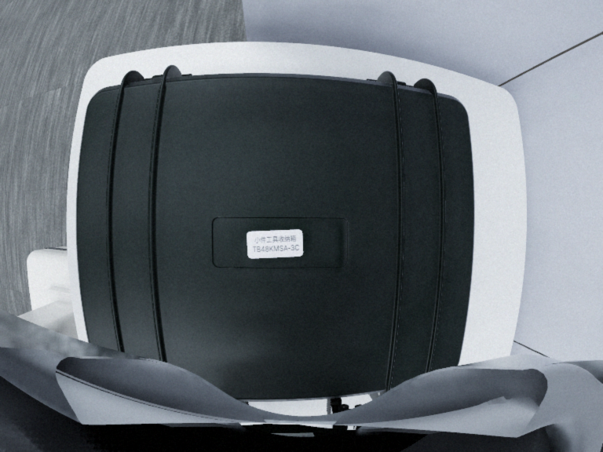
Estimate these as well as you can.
[request] Does the surface at (340, 5) sit beyond the 40 centimeters mark from the camera? Reply YES or NO.
[reply] NO.
[request] In this picture, how far from the camera is the surface at (210, 82)?
[reply] 14.3 centimeters.
[request] Which one is less deep in the scene, the surface at (367, 220) or the surface at (272, 41)?
[reply] The surface at (367, 220).
[request] Please report the distance between the lens and the black box at (269, 209).
[reply] 14.9 centimeters.
[request] Report the depth value at the surface at (209, 213).
[reply] 14.5 centimeters.
[request] What depth would a depth sensor at the camera report for the surface at (344, 136)?
[reply] 15.2 centimeters.
[request] Please give distance of the black box at (269, 209) from the surface at (367, 220).
[reply] 5.4 centimeters.
[request] Depth estimate for the surface at (321, 183), please.
[reply] 15.1 centimeters.
